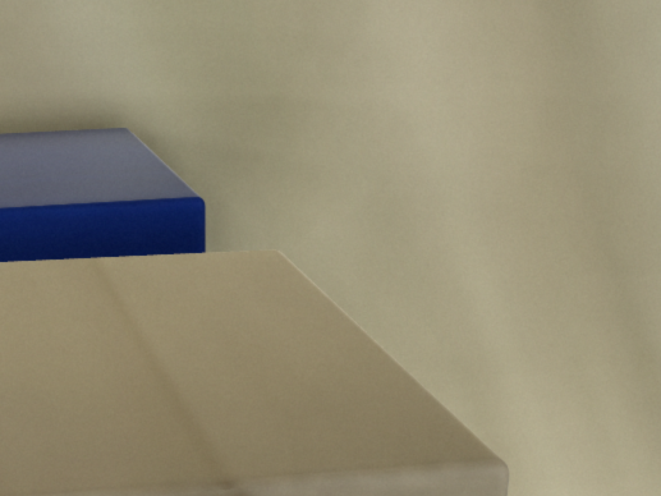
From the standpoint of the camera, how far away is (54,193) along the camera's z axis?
15.9 centimetres

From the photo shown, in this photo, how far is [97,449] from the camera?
8.6 cm

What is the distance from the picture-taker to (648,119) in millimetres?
232

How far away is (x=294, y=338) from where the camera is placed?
10.9cm

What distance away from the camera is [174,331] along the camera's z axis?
4.29 inches

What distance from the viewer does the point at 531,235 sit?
0.231m

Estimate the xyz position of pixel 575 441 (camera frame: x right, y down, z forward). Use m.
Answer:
(0.042, 0.034, 0.244)

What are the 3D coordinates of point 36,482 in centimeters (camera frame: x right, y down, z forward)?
(-1.8, 1.4, 8.1)

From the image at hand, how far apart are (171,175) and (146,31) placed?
4.1 cm

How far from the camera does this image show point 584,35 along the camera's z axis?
225 millimetres

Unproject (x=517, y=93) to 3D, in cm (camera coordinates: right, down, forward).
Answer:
(2.9, -2.4, 22.4)

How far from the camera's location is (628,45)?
228mm

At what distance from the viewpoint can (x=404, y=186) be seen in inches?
8.73

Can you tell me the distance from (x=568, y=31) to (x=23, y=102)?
3.37 inches
